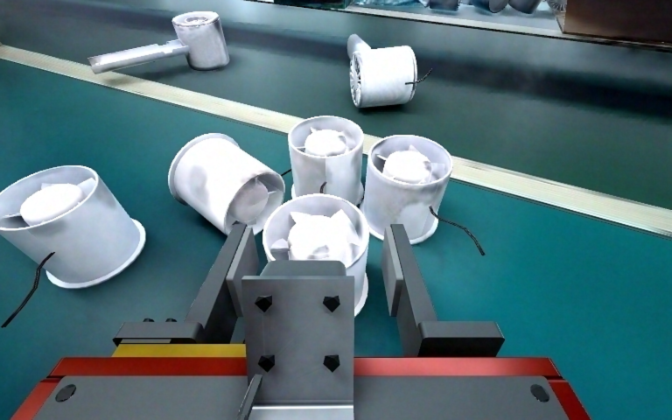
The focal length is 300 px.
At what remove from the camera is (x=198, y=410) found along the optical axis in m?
0.08

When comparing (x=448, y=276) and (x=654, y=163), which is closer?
(x=448, y=276)

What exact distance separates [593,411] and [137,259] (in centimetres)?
25.9

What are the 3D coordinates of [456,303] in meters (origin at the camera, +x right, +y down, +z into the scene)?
(0.069, 0.054, 0.173)

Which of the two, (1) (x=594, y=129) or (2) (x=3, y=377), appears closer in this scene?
(2) (x=3, y=377)

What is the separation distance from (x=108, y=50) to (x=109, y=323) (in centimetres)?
48.5

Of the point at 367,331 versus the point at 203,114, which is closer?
the point at 367,331

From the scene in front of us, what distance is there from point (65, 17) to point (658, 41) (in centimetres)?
104.1

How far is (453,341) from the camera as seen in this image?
100 mm

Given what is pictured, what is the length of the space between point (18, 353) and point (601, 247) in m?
0.35

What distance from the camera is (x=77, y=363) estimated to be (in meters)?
0.09

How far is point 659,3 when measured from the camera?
1.436 ft

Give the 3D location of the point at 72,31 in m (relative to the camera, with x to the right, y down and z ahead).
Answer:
(-0.465, -0.315, 0.528)

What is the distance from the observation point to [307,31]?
20.70 inches

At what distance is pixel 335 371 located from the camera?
0.08 metres

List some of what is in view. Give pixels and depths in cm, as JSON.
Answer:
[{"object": "white fan housing", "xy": [386, 76], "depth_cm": 29.5}, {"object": "white fan insert", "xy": [234, 192], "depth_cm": 16.9}]

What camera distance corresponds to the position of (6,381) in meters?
0.14

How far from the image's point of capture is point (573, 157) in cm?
27.2
